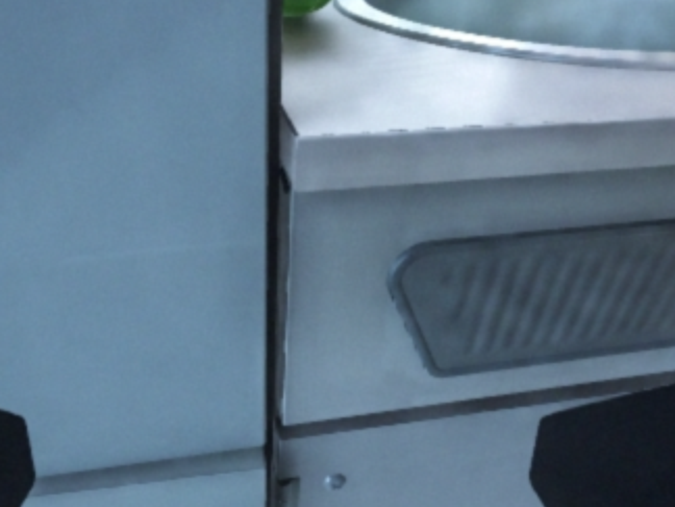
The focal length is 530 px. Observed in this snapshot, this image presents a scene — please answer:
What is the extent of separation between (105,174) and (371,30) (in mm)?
113

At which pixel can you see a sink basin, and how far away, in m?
(392, 5), 0.253 m

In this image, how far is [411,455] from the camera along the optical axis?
172 millimetres

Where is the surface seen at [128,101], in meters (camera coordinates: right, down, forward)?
(-0.035, -0.025, 0.085)

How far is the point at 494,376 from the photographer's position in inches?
6.34

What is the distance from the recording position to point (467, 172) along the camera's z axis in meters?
0.111

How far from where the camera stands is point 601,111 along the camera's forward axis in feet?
0.387

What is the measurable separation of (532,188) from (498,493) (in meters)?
0.128

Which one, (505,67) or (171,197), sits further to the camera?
(505,67)

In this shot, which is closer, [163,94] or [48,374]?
[163,94]

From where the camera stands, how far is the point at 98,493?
0.133 metres

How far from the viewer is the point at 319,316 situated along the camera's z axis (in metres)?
0.129

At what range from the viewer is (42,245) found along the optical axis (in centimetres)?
9.5

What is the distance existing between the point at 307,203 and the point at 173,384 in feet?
0.183

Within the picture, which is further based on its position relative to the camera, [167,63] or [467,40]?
[467,40]

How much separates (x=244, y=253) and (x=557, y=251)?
0.077 metres

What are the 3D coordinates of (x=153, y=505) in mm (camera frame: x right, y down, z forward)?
(-52, 70, 141)

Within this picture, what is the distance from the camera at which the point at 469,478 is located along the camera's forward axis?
0.622 ft
